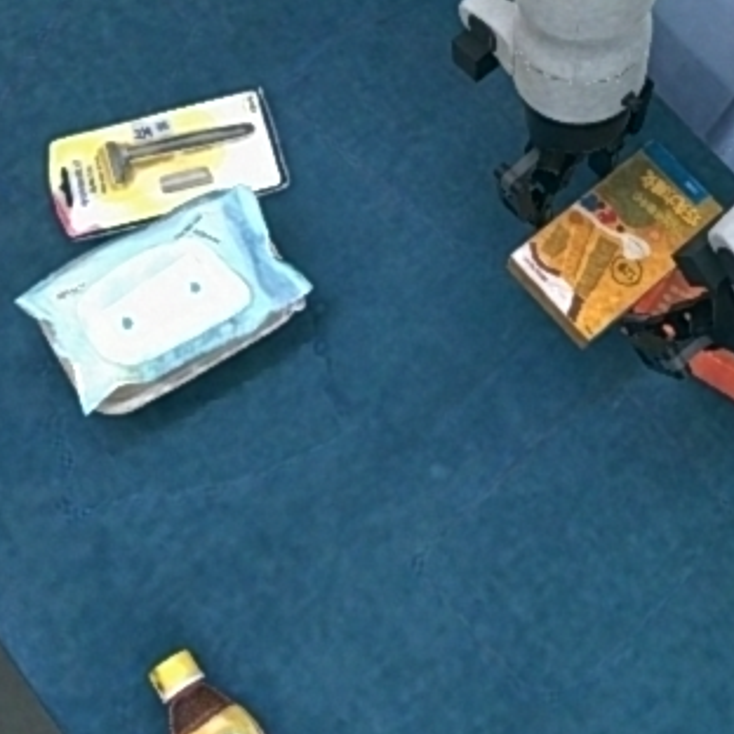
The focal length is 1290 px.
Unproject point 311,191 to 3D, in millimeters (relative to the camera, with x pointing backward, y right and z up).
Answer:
(-1097, -48, 151)

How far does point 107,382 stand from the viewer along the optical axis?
3.176 feet

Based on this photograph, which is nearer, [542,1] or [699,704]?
[542,1]

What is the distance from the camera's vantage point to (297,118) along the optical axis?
3.663ft

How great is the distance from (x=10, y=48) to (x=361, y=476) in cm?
49.7

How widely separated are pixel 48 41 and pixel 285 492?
1.516 ft

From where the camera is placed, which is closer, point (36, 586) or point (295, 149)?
point (36, 586)

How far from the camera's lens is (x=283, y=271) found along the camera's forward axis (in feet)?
3.320

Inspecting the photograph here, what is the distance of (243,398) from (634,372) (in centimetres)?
31.9

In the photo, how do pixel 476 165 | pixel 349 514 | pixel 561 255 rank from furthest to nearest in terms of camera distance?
pixel 476 165 > pixel 349 514 > pixel 561 255

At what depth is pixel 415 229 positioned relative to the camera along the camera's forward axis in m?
1.087

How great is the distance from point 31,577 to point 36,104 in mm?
408

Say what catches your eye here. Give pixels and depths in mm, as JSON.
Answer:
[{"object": "razor blister pack", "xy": [184, 170], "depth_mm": 1098}, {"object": "flat yellow-brown box", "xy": [563, 259], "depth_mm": 957}]

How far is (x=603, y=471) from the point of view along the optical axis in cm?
103.0

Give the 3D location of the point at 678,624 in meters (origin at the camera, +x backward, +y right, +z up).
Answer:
(-0.997, 0.238, -0.196)

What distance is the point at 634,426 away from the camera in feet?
3.411

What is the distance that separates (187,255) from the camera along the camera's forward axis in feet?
3.228

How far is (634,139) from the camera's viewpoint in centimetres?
111.0
